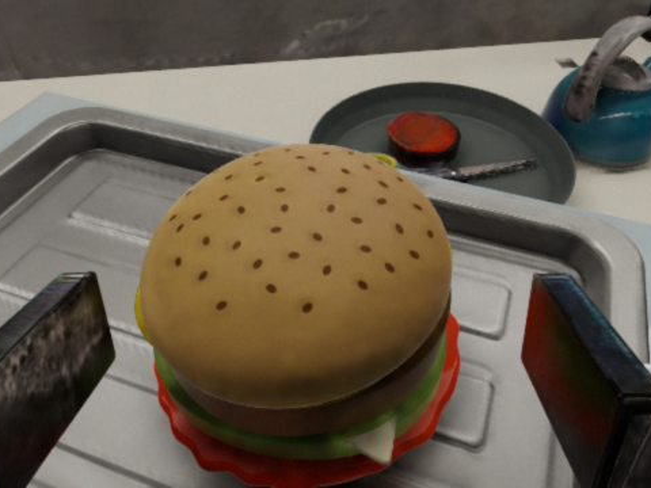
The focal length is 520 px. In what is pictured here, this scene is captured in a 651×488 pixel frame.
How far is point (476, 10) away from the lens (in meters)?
0.971

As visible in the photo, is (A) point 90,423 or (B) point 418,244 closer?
(B) point 418,244

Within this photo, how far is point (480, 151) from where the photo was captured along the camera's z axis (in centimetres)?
53.3

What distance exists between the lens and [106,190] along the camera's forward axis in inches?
7.94

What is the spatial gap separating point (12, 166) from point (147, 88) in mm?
477

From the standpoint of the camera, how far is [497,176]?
19.81 inches

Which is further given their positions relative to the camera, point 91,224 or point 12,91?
point 12,91

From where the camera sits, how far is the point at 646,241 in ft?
0.541

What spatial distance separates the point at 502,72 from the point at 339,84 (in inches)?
8.34

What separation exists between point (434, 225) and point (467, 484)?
65mm

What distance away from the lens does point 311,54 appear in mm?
984

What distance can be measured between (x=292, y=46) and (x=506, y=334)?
2.992 feet

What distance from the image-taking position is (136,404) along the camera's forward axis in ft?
0.460

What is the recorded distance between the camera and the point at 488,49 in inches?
27.61

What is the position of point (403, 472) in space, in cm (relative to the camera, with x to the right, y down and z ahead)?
(1.9, 5.6, 12.6)

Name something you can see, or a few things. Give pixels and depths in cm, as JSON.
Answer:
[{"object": "teal kettle", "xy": [620, 138], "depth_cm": 49.0}, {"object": "hamburger toy", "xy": [351, 260], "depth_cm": 9.4}]

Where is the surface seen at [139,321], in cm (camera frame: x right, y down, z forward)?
(-3.8, 1.6, 10.8)

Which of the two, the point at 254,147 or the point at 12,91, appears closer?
the point at 254,147
